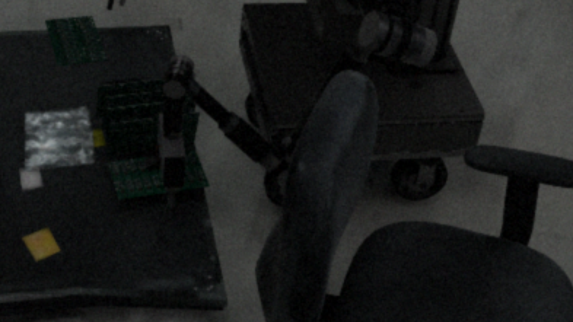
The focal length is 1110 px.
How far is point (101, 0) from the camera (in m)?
3.586
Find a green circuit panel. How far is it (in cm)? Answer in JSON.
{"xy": [146, 133], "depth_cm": 271.0}
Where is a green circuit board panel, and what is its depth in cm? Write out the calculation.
Position in the image: (69, 48)
Endpoints: (51, 43), (98, 37)
Size in pixels = √((98 − 51)² + (43 − 37)²) = 47 px
True size ≈ 13.3 cm
Depth = focal length × true size ÷ size in pixels = 1110 × 13.3 ÷ 47 = 314.1 cm
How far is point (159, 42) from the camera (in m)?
3.169
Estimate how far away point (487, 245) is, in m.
2.262
